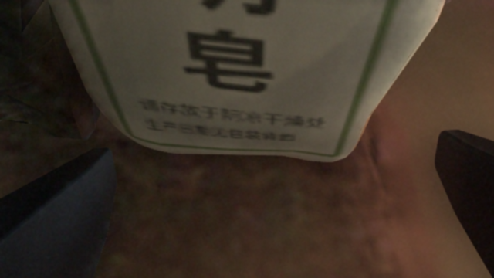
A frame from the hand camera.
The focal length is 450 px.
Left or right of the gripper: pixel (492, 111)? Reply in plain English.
I'm going with right.
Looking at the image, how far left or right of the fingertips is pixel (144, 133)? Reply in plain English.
Roughly 1.3 inches to the left.
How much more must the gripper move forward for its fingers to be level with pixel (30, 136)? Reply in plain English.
1.0 inches more.
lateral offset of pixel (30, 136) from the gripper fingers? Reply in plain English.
2.8 inches to the left or so.
